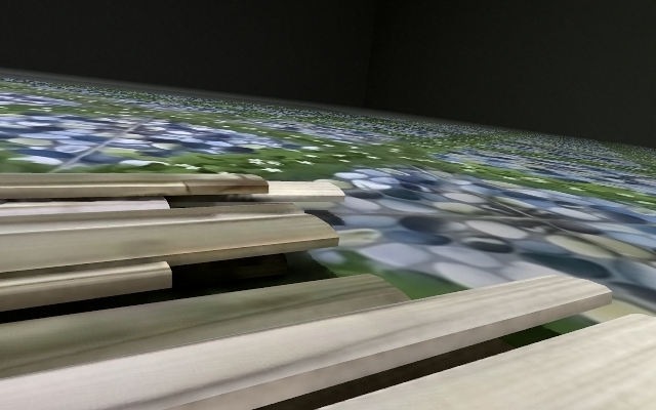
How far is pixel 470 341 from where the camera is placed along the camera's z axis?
0.116 meters

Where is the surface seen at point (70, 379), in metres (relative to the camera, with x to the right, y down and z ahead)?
(-0.048, 0.033, 0.080)

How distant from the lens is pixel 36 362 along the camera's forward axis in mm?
101

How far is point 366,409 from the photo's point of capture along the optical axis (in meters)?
0.086

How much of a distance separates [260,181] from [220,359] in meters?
0.161

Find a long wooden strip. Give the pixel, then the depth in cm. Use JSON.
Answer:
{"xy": [207, 366], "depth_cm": 8.6}

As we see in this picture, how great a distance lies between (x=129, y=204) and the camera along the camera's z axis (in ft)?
0.664

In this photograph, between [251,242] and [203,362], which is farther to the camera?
[251,242]

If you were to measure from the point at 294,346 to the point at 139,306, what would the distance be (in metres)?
0.063

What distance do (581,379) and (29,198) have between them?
220 millimetres

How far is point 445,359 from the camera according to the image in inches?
4.71

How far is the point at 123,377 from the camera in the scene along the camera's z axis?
8.0 cm

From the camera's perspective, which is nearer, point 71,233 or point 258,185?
point 71,233

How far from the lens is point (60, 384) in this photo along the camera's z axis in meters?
0.077

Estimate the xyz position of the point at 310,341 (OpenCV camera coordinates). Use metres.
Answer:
(-0.004, 0.032, 0.099)

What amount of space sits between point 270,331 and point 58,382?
0.045 meters

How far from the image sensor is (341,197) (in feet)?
0.976
